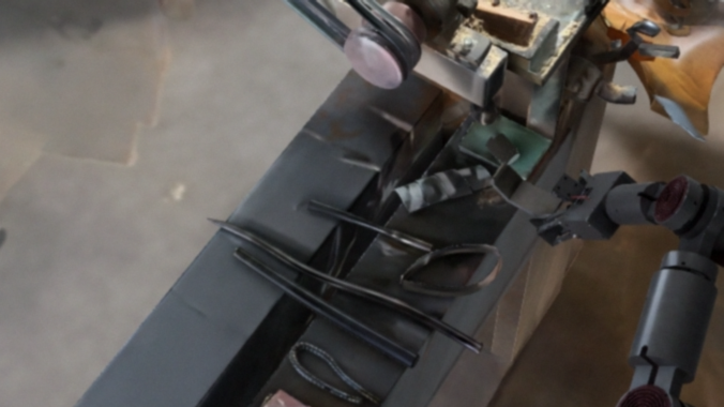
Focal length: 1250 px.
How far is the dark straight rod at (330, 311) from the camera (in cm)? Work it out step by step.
True span ≈ 32.3 cm
Opposite edges: (233, 253), (416, 363)
Apparent span = √((416 - 233)² + (363 - 253)²) = 214 px
Distance = focal length × true span / apparent span = 1250 × 32.3 / 214 = 188.7 cm
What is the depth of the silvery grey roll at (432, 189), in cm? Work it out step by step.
True span ≈ 14.1 cm
Opposite edges: (401, 199), (488, 173)
Apparent span = √((488 - 401)² + (199 - 173)²) = 91 px
Distance = focal length × true span / apparent span = 1250 × 14.1 / 91 = 193.7 cm
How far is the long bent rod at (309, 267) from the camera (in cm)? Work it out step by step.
True span ≈ 46.5 cm
Opposite edges: (205, 219), (482, 347)
Apparent span = √((482 - 205)² + (347 - 219)²) = 305 px
Distance = focal length × true span / apparent span = 1250 × 46.5 / 305 = 190.6 cm
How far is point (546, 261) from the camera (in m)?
2.41
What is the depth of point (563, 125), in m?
1.93
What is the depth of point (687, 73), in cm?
199.0
